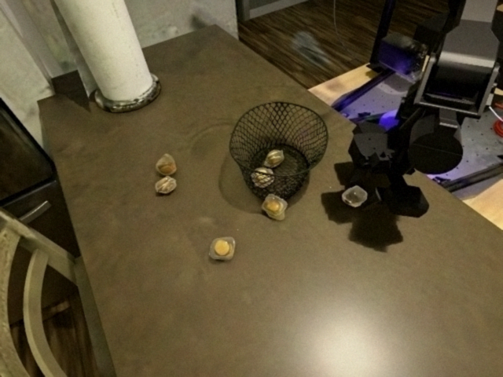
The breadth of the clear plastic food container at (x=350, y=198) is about 4.0 cm.
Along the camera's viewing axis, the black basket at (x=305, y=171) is 49.8 cm out.
